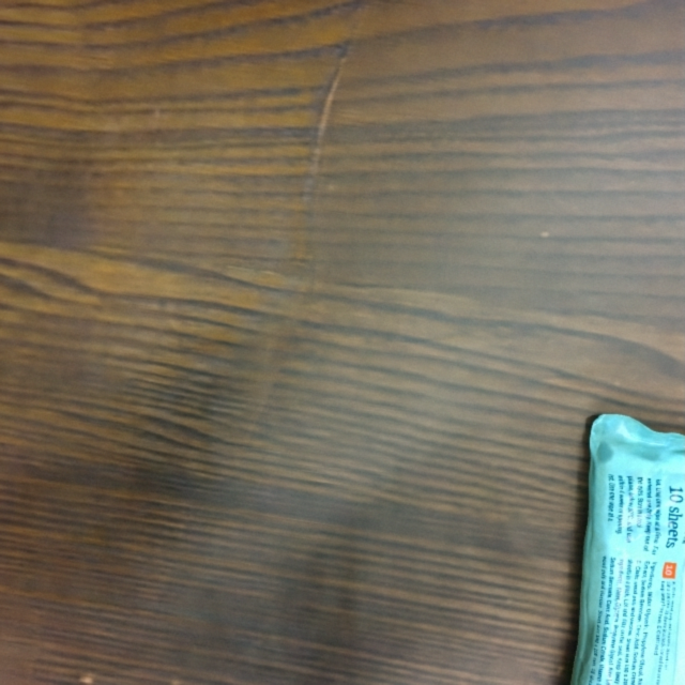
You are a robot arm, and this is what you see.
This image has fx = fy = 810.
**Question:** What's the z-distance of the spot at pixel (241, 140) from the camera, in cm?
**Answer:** Relative to the camera, the spot at pixel (241, 140) sits at a depth of 27.5 cm.

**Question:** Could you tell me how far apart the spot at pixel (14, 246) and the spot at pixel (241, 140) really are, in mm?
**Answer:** The spot at pixel (14, 246) and the spot at pixel (241, 140) are 87 mm apart.

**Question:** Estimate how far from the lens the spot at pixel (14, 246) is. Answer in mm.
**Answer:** The camera is separated from the spot at pixel (14, 246) by 280 mm.

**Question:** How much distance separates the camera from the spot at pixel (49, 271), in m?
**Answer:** The depth of the spot at pixel (49, 271) is 0.279 m.

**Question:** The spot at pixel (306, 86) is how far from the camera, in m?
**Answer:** From where the picture was taken, the spot at pixel (306, 86) is about 0.273 m away.

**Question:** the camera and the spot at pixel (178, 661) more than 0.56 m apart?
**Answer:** No.

